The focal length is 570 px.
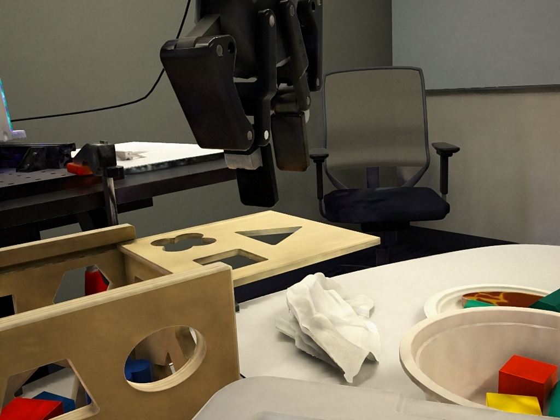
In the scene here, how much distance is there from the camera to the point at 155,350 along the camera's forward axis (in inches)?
15.06

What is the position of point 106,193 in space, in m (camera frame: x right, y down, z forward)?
(-0.159, -0.015, 0.524)

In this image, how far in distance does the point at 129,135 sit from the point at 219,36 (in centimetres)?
200.6

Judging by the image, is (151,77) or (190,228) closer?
(190,228)

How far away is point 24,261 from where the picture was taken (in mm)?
360

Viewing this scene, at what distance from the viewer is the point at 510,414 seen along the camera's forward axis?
0.196 meters

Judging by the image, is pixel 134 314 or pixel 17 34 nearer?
pixel 134 314

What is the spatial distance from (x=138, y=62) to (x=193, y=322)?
2028 millimetres

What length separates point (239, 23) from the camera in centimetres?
27.1

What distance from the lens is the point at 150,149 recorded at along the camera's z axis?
79.6cm

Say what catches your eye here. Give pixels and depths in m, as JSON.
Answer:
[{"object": "wooden shape sorter cube", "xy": [156, 282], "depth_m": 0.277}, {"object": "chair", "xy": [353, 205], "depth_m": 2.247}, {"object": "crumpled white tissue", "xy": [326, 307], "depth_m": 0.533}]

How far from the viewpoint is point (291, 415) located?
20.2 centimetres

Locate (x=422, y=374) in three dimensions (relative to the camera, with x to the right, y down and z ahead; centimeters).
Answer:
(8.5, 9.8, 33.8)

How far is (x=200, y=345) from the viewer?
0.300m

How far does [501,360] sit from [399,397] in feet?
0.809

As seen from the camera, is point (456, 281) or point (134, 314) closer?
point (134, 314)

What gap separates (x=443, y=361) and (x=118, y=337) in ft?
0.800

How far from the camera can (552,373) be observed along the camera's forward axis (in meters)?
0.376
